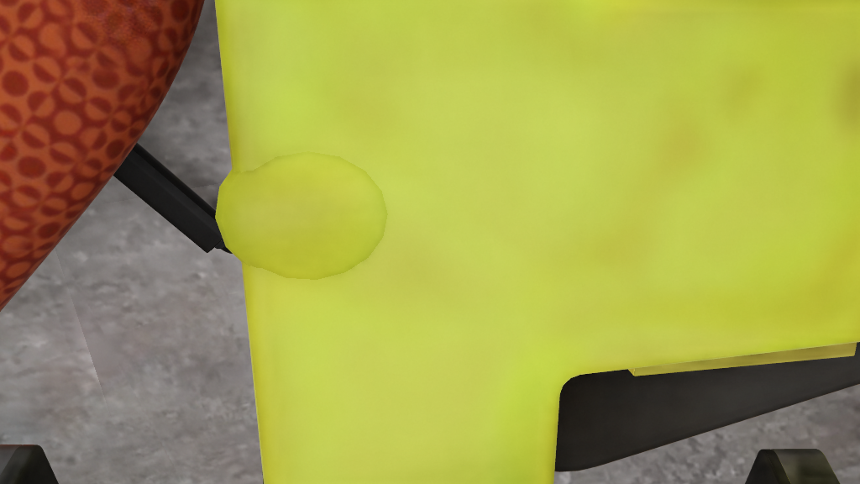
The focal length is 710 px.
To be level with the spot at x=170, y=45, the gripper must still advance 0.29 m.
To be level with the spot at x=6, y=62, the gripper must still advance 0.26 m.
Distance from the fingertips to the spot at x=795, y=370: 0.06 m.
